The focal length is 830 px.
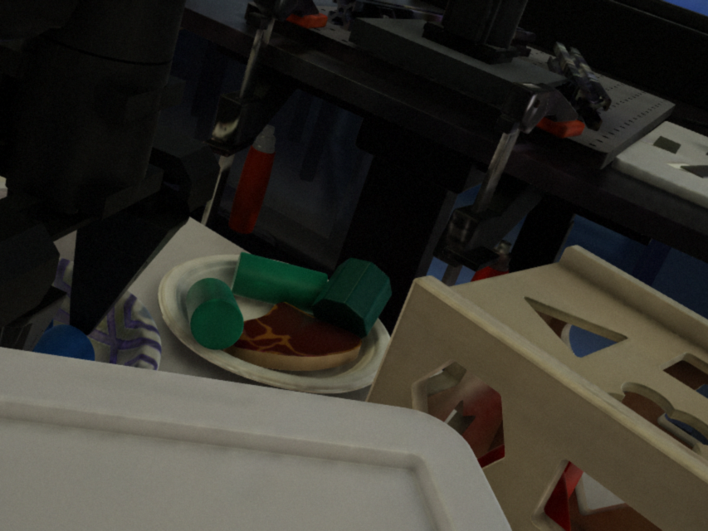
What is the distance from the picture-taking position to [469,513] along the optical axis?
228 mm

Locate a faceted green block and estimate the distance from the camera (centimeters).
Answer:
(365, 293), 52.9 centimeters

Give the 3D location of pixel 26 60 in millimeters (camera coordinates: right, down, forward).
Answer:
(-123, -77, 309)

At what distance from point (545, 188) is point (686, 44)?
0.695 metres

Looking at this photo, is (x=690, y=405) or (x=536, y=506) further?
(x=690, y=405)

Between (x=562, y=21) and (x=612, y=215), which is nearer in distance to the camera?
(x=612, y=215)

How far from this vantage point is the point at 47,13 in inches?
10.45

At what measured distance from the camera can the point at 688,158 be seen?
2.209 ft

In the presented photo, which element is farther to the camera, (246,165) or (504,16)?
(246,165)

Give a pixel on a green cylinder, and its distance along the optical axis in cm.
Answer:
(216, 317), 45.5 cm

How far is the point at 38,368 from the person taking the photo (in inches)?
8.83

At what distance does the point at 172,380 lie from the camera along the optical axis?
0.239 meters

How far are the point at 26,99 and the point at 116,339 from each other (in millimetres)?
155

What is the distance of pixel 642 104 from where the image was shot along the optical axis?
861 millimetres

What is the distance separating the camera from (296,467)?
0.231 meters

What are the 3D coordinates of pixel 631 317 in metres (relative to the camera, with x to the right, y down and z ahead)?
(0.129, 0.024, 0.390)

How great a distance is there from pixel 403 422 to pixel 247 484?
5.9 centimetres

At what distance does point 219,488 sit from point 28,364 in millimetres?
63

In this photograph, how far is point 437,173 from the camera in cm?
64.5
